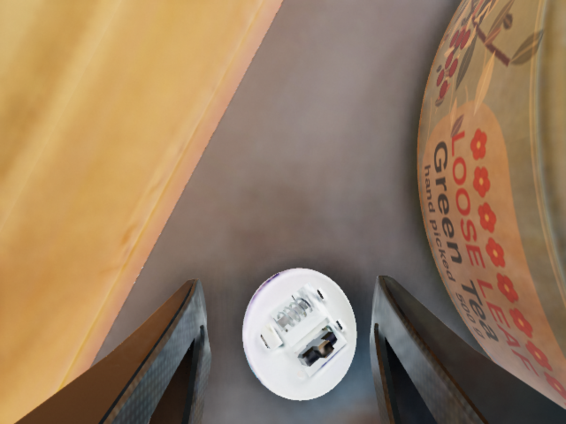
> depth from camera for pixel [328, 78]
No need to be exact.
12 centimetres
> How far is pixel [456, 128] from where the picture was taken? No need to be exact.
8 centimetres
> I'd like the distance from the camera to pixel [256, 235]. No need to be exact.
12 centimetres
